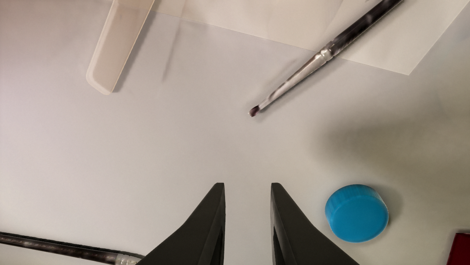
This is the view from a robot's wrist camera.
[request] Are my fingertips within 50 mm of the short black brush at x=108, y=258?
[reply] no
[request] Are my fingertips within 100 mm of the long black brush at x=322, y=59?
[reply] yes
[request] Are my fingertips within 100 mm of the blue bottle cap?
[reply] yes
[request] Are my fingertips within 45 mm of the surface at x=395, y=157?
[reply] no
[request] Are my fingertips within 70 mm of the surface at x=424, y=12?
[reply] no
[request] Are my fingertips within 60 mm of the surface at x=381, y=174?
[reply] no
